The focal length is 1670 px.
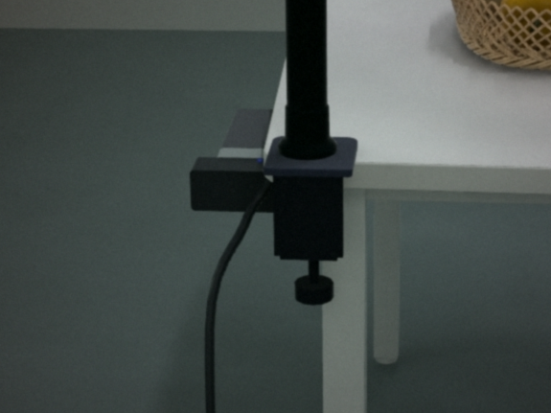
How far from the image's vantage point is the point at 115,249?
3187 mm

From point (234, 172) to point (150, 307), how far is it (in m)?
1.456

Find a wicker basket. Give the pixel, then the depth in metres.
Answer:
[486, 38], 1.700 metres

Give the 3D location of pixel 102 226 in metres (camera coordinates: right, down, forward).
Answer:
(-0.343, 0.040, 3.296)

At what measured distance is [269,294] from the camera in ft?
9.789

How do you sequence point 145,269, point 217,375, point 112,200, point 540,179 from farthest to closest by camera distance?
point 112,200, point 145,269, point 217,375, point 540,179

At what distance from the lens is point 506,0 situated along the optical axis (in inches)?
66.51

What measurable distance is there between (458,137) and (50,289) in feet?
5.386

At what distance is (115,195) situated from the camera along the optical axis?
3451 mm

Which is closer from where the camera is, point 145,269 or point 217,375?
point 217,375

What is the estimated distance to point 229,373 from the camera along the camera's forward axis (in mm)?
2703

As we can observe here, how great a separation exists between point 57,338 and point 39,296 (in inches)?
7.11

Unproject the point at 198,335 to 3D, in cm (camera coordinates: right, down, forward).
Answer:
(-13.0, 22.0, 283.3)

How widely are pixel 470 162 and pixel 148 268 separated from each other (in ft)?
5.646

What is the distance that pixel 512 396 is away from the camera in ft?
8.576

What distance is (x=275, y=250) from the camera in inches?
56.65

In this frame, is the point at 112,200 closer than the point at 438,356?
No

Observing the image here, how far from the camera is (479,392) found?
2.627 metres
